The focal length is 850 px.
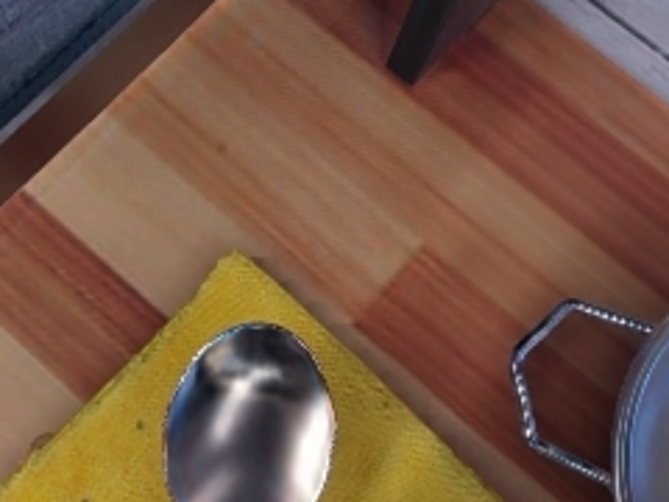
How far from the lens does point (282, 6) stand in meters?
0.24

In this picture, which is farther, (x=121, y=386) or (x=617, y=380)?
(x=617, y=380)

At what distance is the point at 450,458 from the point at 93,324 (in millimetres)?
93

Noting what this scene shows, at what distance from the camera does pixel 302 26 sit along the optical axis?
0.777 feet

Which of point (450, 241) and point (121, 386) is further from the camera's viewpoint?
point (450, 241)

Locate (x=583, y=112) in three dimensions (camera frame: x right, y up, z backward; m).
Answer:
(0.068, 0.038, -0.239)

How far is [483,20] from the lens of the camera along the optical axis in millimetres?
244

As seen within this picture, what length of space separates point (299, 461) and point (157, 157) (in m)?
0.10

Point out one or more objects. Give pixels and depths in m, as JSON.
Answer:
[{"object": "metal spoon", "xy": [224, 402], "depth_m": 0.160}]

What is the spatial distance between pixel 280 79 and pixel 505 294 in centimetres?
8.3

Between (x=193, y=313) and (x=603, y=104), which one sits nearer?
(x=193, y=313)

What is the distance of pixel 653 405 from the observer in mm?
214

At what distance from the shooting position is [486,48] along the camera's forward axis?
24.1 cm

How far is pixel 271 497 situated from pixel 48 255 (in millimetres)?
92

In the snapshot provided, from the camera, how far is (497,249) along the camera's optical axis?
22.6 centimetres

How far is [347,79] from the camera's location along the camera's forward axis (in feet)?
0.77

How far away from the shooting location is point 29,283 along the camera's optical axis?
209mm

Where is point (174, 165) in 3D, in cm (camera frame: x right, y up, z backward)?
(-4.3, 2.2, -22.2)
